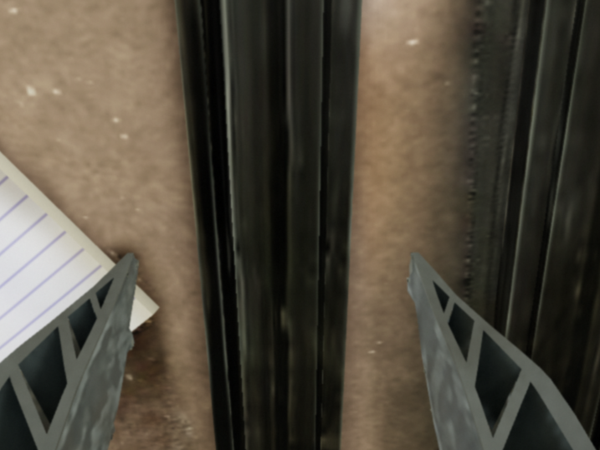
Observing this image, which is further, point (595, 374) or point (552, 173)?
point (595, 374)

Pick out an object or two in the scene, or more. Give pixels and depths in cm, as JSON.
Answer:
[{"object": "black profile", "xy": [280, 309], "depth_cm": 18.9}]

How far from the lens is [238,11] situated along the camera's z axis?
0.149 m

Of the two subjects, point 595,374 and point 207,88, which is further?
point 595,374

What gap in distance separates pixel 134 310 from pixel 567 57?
14.2 cm

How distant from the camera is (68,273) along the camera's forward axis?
0.617 ft

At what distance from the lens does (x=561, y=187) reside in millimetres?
172

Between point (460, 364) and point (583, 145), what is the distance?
8.6 centimetres

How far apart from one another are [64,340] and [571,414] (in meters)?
0.088

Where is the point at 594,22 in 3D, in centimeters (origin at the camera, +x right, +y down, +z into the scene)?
(7.0, -4.8, 15.2)

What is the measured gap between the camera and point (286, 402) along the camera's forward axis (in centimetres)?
20.7

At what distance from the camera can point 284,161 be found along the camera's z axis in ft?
0.547

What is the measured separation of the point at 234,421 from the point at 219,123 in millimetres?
107

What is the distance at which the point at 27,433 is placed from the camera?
0.113 metres

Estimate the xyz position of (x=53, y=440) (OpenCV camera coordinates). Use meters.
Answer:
(-0.039, 0.034, 0.096)

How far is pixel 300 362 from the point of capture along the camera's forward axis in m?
0.199

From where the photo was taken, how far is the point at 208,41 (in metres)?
0.154

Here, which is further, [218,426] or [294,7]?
[218,426]
